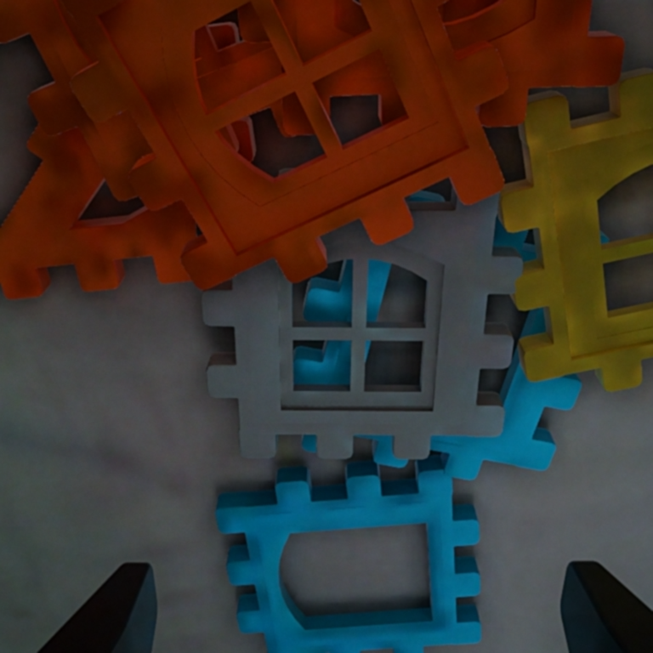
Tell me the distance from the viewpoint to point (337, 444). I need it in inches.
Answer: 5.6 inches.
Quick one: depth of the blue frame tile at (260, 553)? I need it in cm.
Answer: 16.1 centimetres.
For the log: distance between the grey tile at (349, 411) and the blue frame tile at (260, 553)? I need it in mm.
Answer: 43 millimetres.
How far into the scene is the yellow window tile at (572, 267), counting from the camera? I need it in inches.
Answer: 5.0 inches.
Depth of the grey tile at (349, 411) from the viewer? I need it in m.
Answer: 0.139 metres.
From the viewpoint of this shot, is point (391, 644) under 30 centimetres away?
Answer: Yes.
